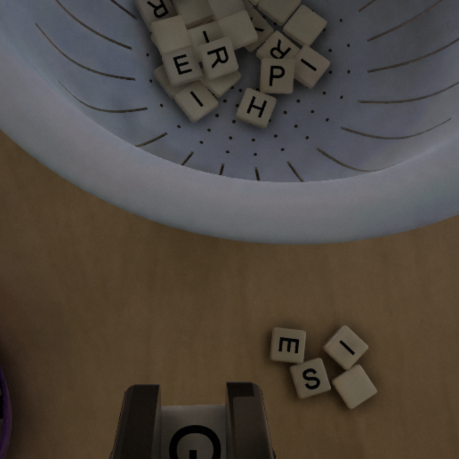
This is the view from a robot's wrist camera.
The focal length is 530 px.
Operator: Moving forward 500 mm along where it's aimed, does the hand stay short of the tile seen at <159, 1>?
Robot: No.
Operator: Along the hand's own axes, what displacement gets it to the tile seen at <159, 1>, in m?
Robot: Left 0.023 m; up 0.106 m; forward 0.245 m.
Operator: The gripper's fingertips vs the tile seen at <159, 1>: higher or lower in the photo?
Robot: Lower.
